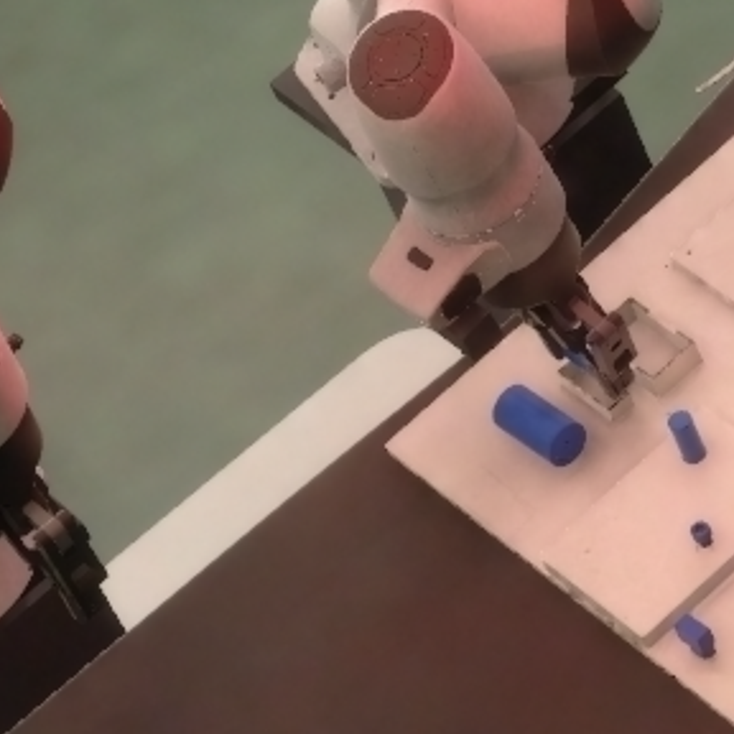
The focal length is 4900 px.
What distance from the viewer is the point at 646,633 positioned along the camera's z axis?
308.0 cm

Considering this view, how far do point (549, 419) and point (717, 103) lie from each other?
32.4 cm

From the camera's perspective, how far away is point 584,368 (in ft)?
10.52

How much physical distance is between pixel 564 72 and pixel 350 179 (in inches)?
57.63

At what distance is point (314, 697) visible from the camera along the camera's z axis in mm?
3160

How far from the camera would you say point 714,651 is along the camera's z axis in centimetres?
306.8

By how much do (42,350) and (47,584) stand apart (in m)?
1.18

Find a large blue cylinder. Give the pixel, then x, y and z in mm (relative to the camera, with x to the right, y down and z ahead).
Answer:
[554,439], at (122, 47, 3179)

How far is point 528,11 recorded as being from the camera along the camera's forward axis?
9.805 ft

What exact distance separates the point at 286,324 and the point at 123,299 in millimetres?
173

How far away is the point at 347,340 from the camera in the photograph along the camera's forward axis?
435.4cm

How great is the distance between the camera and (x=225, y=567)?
128.29 inches

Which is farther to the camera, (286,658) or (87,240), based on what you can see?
(87,240)

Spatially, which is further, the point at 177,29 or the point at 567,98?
the point at 177,29

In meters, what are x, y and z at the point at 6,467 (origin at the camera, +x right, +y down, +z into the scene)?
(-0.204, 0.057, 2.777)

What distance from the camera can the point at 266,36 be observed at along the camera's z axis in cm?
462.4

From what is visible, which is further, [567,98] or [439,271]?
[567,98]

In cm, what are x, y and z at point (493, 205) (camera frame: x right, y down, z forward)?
(7.8, -9.9, 300.8)
